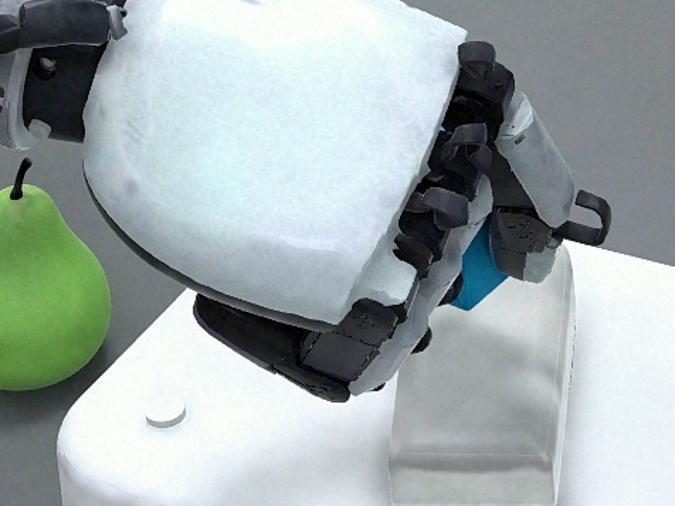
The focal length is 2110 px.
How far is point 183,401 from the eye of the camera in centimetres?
72.2

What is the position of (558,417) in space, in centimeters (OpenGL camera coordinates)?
(6.9, -5.2, -66.0)

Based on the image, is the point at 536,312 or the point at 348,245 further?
the point at 536,312

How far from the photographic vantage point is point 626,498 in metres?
0.66

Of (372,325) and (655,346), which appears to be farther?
(655,346)

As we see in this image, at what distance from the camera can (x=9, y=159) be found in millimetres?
1032

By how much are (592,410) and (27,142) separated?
232 mm

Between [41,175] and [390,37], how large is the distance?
0.50 meters

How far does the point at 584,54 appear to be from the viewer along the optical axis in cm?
104.8

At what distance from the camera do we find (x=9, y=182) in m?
1.02

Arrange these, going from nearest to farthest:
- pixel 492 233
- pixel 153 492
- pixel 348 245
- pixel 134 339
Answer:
pixel 348 245
pixel 492 233
pixel 153 492
pixel 134 339

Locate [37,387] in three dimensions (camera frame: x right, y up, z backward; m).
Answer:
(-0.124, -0.056, -0.875)

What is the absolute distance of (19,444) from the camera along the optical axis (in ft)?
2.82

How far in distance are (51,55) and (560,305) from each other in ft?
0.76

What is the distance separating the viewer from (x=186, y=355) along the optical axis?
2.452ft

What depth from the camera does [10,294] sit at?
849 mm

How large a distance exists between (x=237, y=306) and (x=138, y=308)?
385 mm
